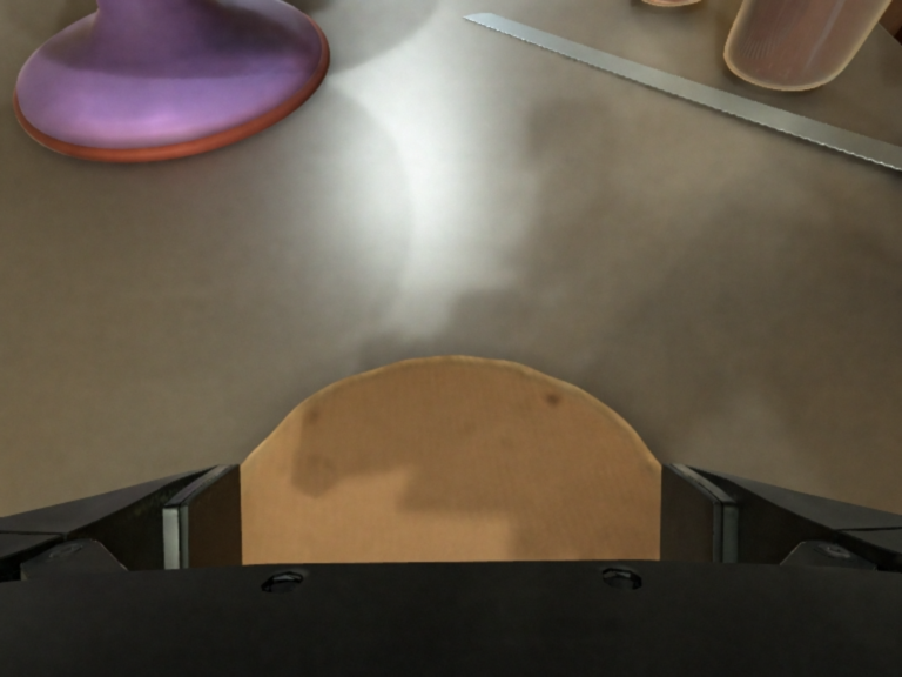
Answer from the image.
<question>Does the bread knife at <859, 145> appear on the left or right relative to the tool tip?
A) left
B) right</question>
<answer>B</answer>
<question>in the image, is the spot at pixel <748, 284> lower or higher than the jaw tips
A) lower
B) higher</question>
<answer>B</answer>
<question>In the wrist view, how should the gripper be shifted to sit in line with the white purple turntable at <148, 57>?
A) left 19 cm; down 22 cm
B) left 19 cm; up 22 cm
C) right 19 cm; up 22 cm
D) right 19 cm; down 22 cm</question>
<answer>B</answer>
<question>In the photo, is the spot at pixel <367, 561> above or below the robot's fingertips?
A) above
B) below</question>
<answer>B</answer>
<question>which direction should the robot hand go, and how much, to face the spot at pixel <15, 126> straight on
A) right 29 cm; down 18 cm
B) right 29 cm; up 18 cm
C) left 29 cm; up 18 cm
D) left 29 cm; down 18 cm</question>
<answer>C</answer>
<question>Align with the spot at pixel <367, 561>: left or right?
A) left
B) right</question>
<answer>A</answer>
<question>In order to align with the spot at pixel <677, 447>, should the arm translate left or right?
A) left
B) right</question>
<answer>B</answer>
